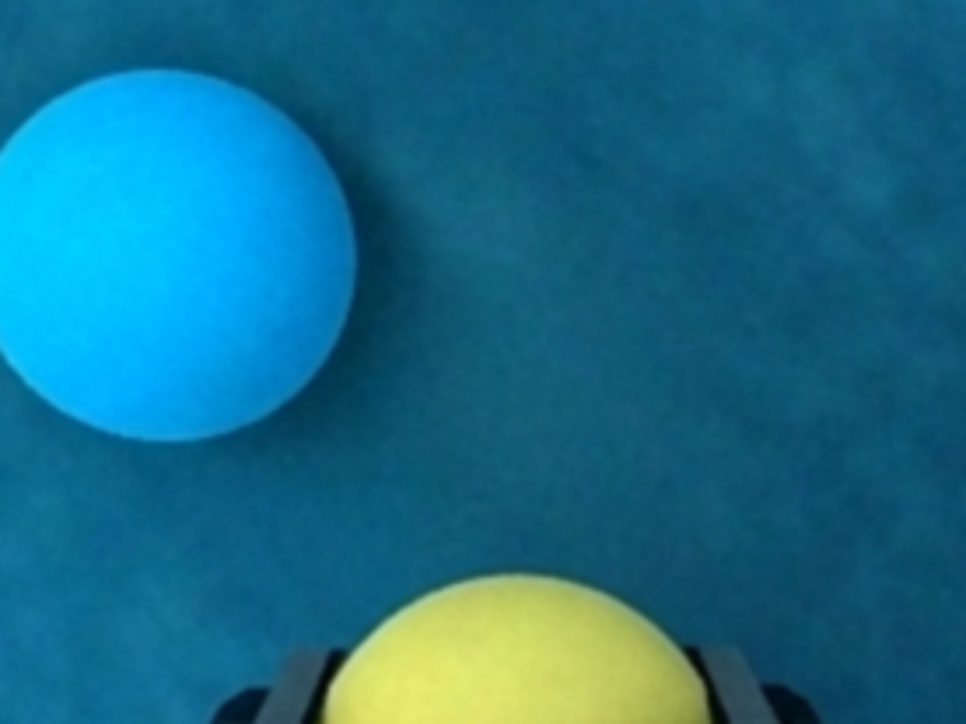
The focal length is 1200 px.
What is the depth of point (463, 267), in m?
0.239
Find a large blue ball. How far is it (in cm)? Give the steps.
Location: (117, 194)
Edge pixels: (164, 69), (164, 439)
Apparent span = 439 - 69 = 370 px
True span ≈ 5.9 cm
Depth = focal length * true span / apparent span = 1200 * 5.9 / 370 = 19.1 cm
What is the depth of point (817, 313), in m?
0.241
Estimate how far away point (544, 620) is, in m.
0.128
